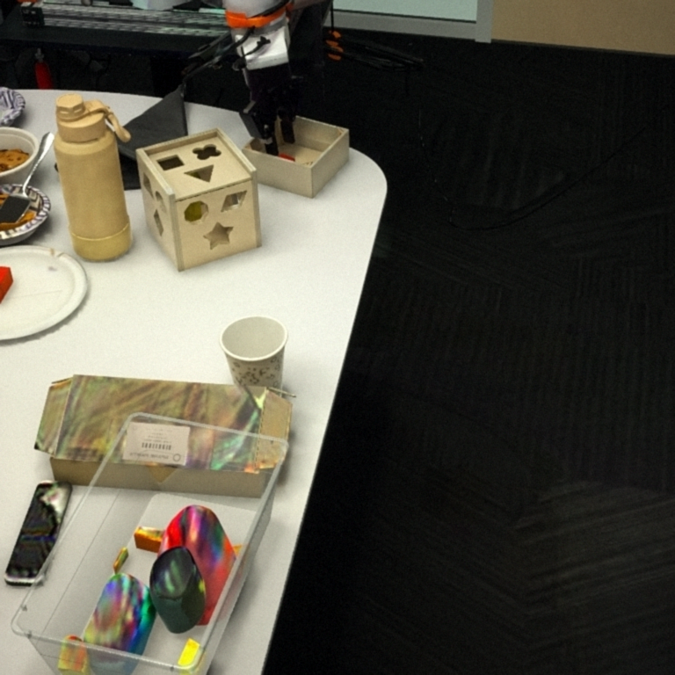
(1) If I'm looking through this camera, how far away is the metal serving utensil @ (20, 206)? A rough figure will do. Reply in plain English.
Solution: Roughly 2.0 m.
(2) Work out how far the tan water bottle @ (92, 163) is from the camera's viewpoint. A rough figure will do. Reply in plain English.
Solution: Somewhere near 1.8 m.
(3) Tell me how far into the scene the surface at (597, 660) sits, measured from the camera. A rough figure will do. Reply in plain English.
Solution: 2.2 m, roughly.
